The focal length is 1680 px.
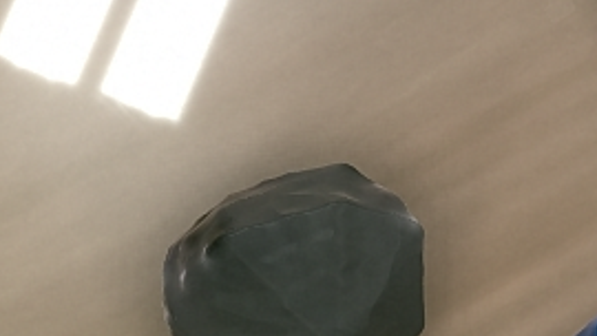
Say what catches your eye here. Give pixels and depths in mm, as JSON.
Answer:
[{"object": "grey mineral", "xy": [332, 301], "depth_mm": 156}]

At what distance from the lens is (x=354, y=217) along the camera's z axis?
0.157m

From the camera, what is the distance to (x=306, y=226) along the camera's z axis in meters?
0.156

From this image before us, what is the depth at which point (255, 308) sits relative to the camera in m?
0.158

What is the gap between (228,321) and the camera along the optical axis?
16.0 cm

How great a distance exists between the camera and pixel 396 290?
159mm

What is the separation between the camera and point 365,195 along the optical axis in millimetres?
160

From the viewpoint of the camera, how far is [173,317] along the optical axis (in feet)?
0.538
